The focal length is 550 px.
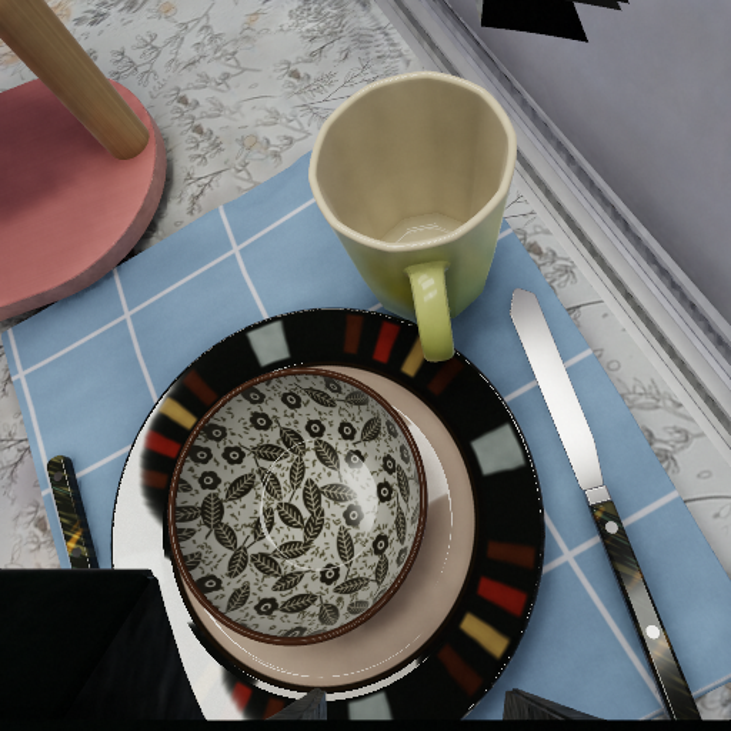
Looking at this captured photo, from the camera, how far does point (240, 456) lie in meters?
0.284

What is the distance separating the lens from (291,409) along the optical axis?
11.14 inches

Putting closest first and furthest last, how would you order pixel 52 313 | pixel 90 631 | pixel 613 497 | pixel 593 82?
pixel 90 631 → pixel 613 497 → pixel 593 82 → pixel 52 313

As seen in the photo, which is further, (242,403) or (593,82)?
(593,82)

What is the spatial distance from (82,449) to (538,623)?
0.273 m

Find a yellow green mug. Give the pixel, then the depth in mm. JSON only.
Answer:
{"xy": [427, 236], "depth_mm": 321}

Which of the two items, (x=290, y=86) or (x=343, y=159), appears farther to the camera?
(x=290, y=86)

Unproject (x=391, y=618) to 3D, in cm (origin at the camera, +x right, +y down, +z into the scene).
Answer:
(1.3, 12.4, 26.6)

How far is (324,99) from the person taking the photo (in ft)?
1.249

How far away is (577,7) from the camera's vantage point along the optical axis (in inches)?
11.72

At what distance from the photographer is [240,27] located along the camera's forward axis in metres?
0.415

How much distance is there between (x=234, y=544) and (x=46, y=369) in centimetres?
18.3

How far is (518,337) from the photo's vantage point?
301mm

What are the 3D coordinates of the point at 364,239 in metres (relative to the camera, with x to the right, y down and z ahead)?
(0.000, -0.049, 0.214)

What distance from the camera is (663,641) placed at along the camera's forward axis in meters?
0.241

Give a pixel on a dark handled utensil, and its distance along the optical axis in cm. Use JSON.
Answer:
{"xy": [676, 680], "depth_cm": 23.6}

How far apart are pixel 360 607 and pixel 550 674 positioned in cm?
9.8

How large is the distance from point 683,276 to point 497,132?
0.182 meters

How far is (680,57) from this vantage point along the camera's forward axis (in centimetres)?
25.2
